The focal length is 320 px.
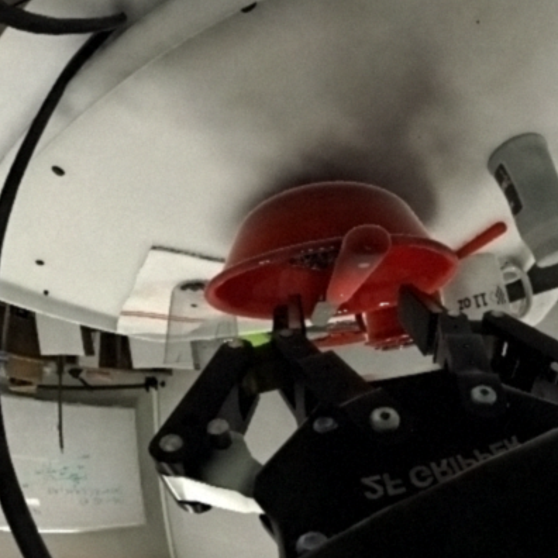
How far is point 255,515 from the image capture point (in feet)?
4.023

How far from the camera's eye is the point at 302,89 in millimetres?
113

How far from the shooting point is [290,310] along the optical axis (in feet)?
0.456

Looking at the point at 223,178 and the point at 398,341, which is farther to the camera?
the point at 398,341

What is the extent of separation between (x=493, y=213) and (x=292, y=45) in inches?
8.73

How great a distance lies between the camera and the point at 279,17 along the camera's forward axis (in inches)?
3.19

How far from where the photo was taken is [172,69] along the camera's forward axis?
0.099m

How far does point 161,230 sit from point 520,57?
0.243 metres

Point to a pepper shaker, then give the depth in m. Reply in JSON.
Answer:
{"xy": [522, 171], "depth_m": 0.133}

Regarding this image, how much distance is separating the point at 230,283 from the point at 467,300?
25.2 centimetres

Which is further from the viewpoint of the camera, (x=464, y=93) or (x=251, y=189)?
(x=251, y=189)

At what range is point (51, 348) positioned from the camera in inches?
47.44

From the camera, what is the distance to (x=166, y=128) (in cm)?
12.9

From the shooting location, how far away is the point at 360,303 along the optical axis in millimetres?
271

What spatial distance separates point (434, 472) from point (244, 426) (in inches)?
2.57

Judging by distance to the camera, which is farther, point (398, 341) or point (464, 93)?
point (398, 341)

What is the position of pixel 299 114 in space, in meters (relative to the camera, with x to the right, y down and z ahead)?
(0.009, -0.071, 0.127)

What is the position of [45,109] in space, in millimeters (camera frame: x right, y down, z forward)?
(-76, -50, 73)
